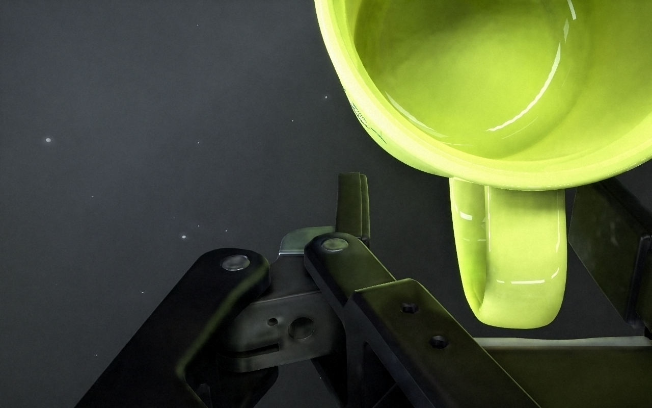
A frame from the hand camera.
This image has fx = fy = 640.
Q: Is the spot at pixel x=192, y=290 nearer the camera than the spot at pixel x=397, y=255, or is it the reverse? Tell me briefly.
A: The spot at pixel x=192, y=290.
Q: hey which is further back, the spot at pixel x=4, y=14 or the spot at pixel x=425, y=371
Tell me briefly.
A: The spot at pixel x=4, y=14 is deeper.
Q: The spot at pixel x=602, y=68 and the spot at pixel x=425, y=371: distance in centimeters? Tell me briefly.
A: I'd say 13.6 cm.
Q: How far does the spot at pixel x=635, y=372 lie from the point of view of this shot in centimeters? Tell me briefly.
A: About 9.0 cm from the camera.
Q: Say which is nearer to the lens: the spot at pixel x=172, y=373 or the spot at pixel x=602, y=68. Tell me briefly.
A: The spot at pixel x=172, y=373 is in front.
